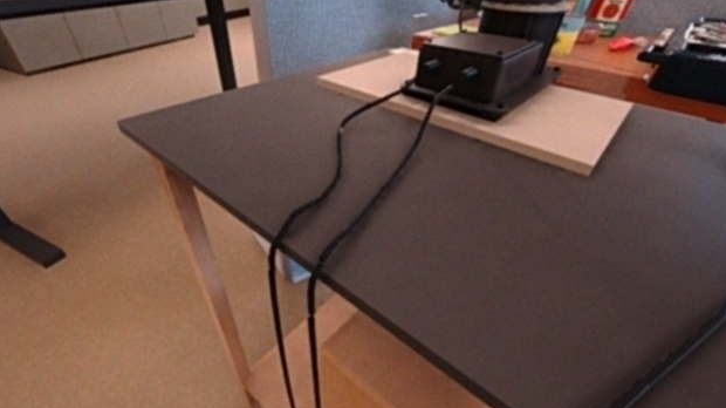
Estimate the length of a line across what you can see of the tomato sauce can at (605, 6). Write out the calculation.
True span ≈ 6.8 cm
Endpoints: (593, 1), (625, 16)
Span in pixels = √((625 − 593)² + (16 − 1)²) = 35 px
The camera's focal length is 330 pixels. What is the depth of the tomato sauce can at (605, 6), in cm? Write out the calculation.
Distance from the camera = focal length × true span ÷ span in pixels = 330 × 6.8 ÷ 35 = 64.1 cm
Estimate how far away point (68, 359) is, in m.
0.878
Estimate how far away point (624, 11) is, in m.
0.662
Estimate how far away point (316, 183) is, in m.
0.256
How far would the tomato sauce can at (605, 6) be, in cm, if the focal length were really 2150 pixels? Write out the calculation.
Distance from the camera = focal length × true span ÷ span in pixels = 2150 × 6.8 ÷ 35 = 417.7 cm
